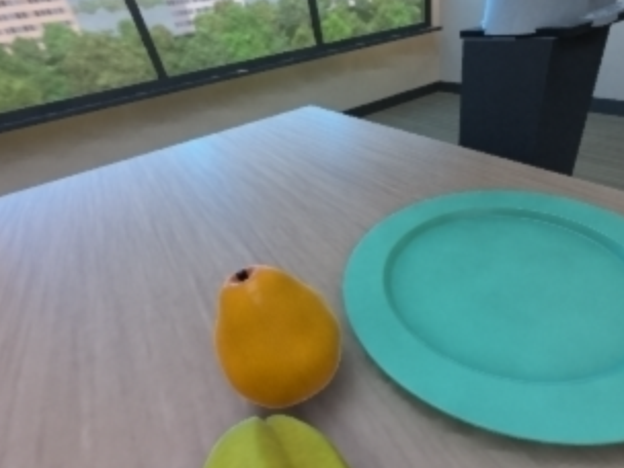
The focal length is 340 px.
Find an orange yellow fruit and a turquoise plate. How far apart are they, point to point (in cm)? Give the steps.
Orange yellow fruit: at (263, 341), depth ≈ 16.8 cm
Turquoise plate: at (479, 347), depth ≈ 21.1 cm
Difference in the image plane ≈ 12.3 cm
Depth difference = 21.1 - 16.8 = 4.3 cm
Total distance = √(difference in the image plane² + depth difference²) = √(12.3² + 4.3²) = 13.0 cm
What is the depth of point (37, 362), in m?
0.256
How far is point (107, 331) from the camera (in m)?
0.273
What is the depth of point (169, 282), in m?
0.316
